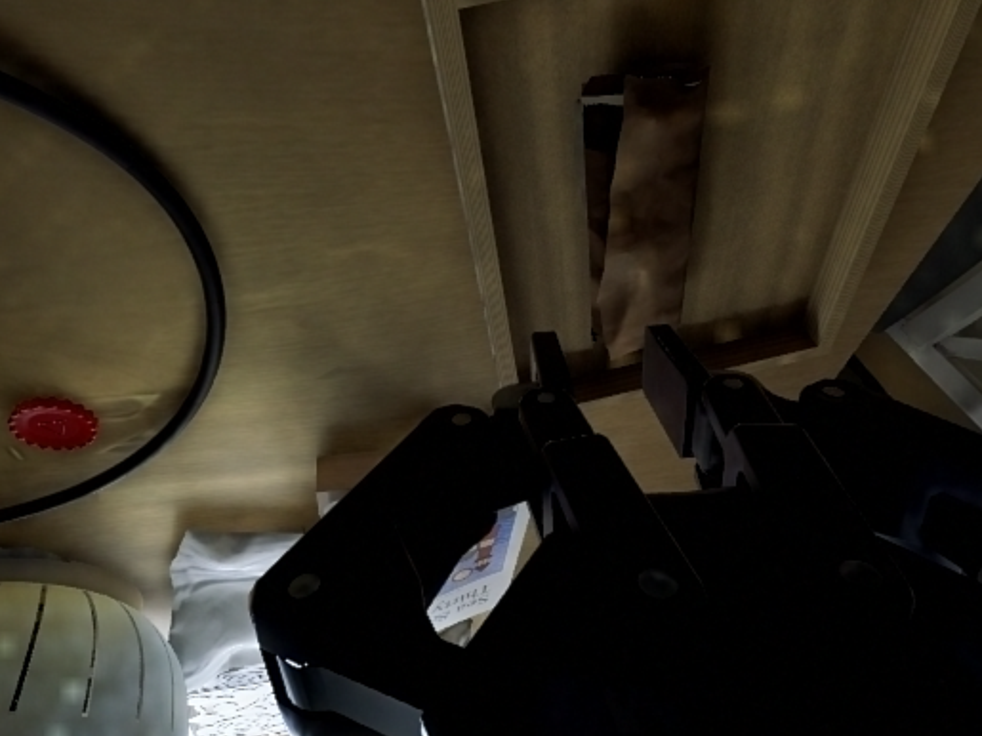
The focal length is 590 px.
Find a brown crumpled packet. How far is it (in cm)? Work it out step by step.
Location: (635, 185)
Edge pixels: (581, 203), (693, 215)
Size in the image = √((693 - 581)² + (215 - 203)²) = 113 px
True size ≈ 4.2 cm
Depth = focal length · true size / size in the image = 590 · 4.2 / 113 = 21.9 cm
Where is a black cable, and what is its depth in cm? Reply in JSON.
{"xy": [105, 138], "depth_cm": 17.7}
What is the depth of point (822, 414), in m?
0.12
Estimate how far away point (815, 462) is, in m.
0.09
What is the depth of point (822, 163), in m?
0.24
